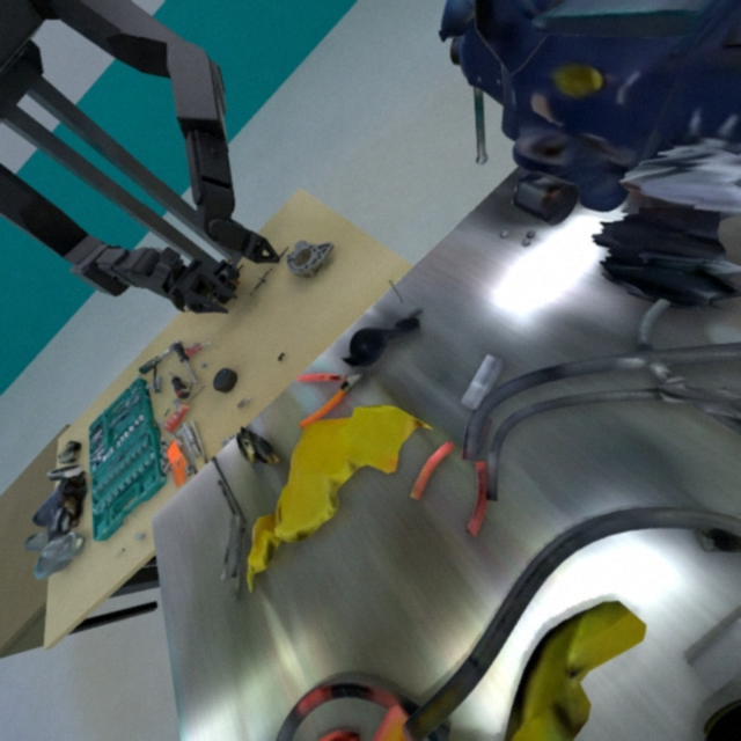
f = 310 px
<question>What's the biggest dimension of the dark metal cylinder? No need to be exact.</question>
<answer>4 inches</answer>
